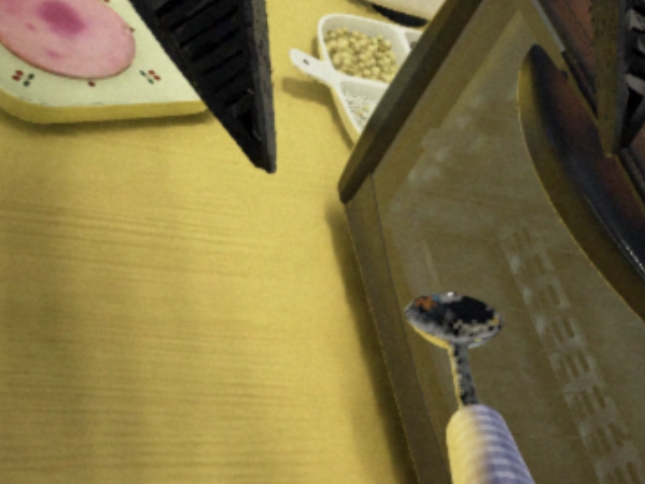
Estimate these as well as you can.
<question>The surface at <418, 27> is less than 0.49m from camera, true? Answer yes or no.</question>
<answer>No.</answer>
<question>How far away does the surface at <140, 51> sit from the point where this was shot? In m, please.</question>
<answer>0.597m, roughly.</answer>
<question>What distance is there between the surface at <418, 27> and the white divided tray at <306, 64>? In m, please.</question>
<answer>The distance is about 0.191m.</answer>
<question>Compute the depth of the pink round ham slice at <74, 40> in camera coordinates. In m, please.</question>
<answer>It's roughly 0.571m from the lens.</answer>
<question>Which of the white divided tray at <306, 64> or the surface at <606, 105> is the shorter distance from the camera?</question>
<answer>the surface at <606, 105></answer>
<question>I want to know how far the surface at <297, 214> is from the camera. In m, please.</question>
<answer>The surface at <297, 214> sits about 0.560m away.</answer>
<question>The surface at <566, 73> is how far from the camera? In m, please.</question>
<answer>Looks like 0.377m.</answer>
